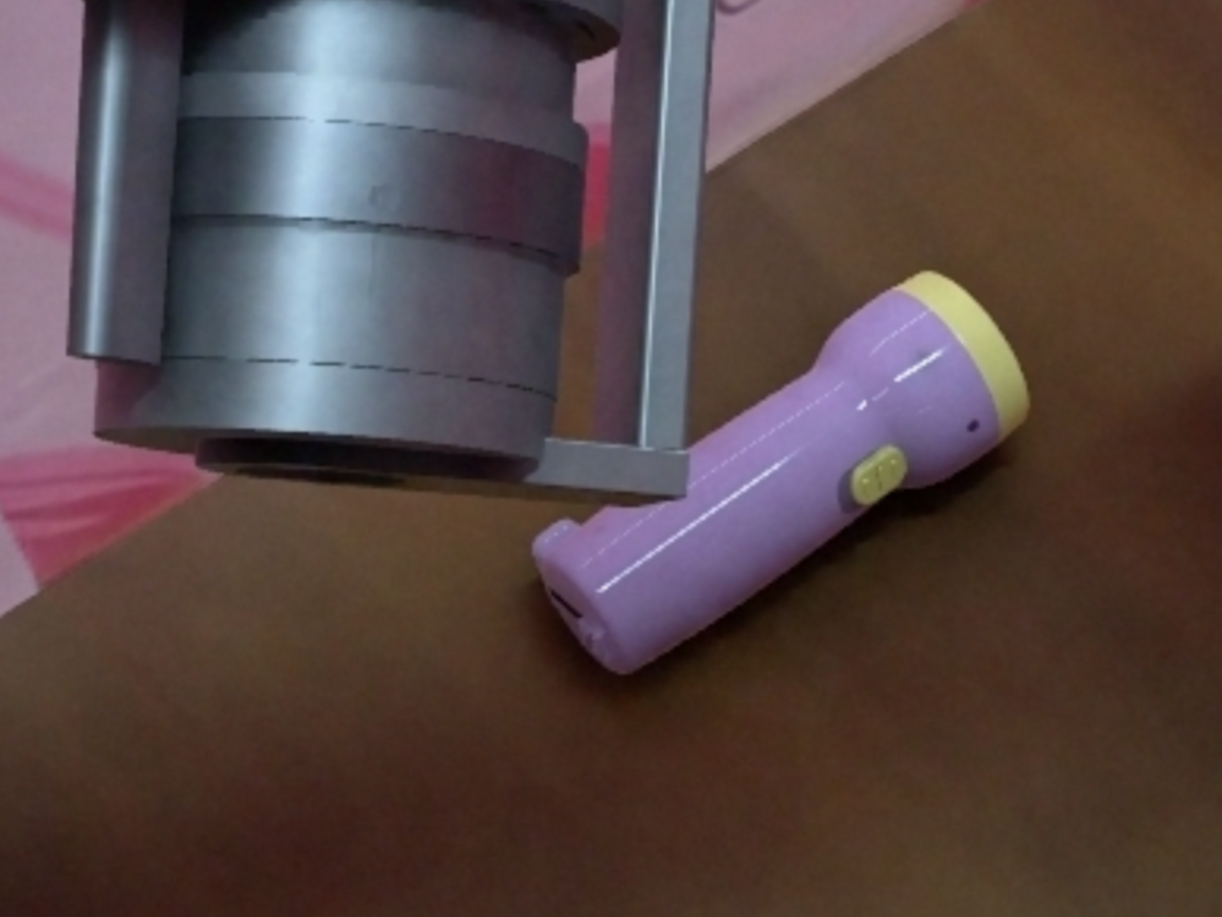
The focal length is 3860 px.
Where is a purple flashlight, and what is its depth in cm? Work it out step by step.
Position in the image: (628, 587)
Opposite edges: (570, 628), (998, 328)
Span in the image = √((998 − 570)² + (628 − 328)²) = 523 px
Real span ≈ 12.3 cm
Distance = focal length × real span ÷ span in the image = 3860 × 12.3 ÷ 523 = 90.8 cm
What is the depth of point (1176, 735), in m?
0.893
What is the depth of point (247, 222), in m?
0.519
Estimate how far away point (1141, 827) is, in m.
0.880
